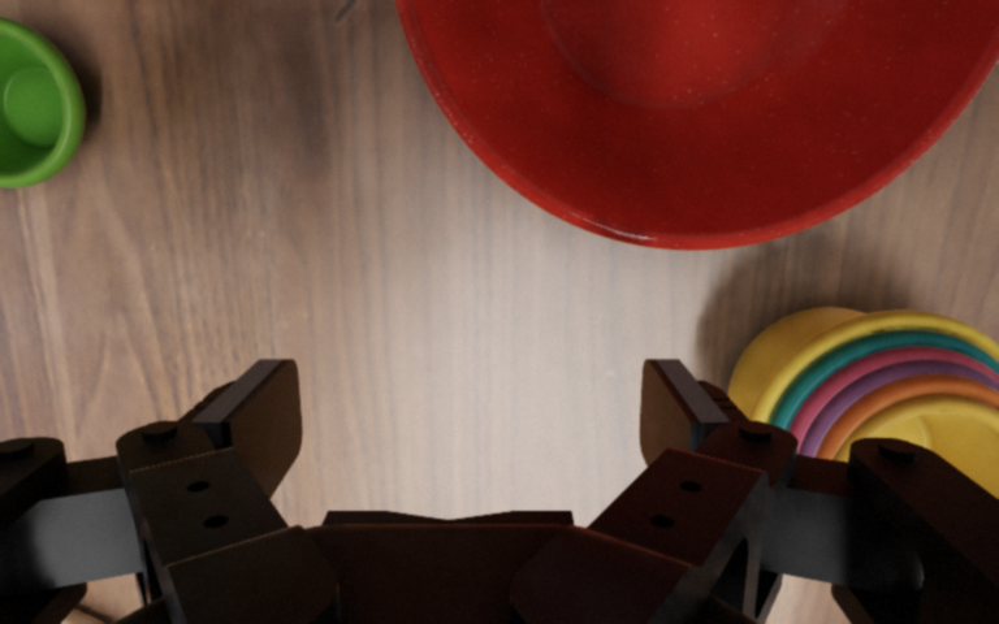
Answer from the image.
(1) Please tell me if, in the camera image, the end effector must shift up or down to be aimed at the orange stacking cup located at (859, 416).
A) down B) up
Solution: A
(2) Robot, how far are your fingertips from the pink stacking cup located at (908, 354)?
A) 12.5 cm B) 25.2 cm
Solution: A
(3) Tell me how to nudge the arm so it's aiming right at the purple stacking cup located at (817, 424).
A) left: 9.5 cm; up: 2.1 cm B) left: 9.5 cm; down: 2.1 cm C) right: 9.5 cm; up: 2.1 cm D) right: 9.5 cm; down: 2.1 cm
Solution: D
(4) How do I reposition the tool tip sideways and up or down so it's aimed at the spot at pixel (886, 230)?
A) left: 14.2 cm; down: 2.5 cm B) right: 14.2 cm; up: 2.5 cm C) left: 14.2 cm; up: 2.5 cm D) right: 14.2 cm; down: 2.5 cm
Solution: B
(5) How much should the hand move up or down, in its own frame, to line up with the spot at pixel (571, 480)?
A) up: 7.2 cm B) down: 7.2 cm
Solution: B
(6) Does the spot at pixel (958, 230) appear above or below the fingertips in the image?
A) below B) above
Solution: B
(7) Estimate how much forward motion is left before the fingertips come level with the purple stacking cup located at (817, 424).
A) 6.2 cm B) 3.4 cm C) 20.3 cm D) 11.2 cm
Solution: B
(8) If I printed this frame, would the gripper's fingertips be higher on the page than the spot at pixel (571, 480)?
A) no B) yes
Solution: B
